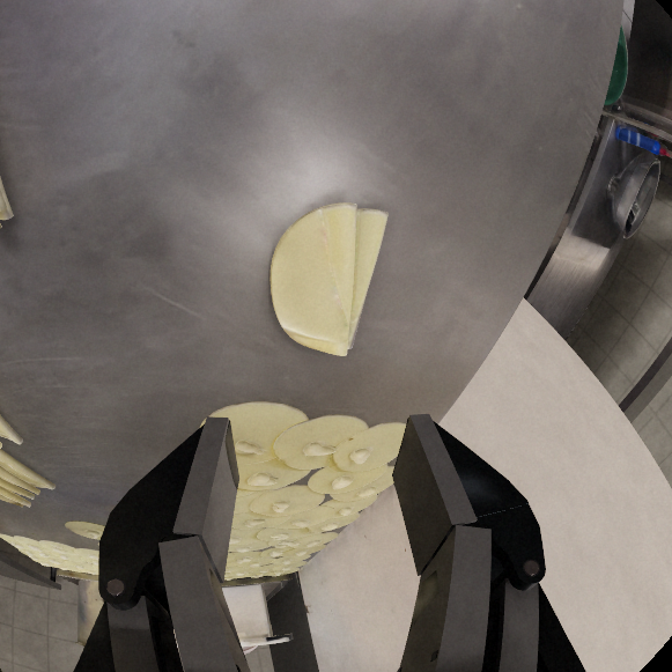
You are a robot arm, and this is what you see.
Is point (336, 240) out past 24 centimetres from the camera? No.
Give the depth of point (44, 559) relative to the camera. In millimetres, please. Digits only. 427
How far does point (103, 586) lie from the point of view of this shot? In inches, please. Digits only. 1.5
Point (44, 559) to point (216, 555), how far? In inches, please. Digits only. 33.5
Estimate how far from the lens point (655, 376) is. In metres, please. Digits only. 0.903
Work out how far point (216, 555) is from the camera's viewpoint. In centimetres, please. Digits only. 6.2
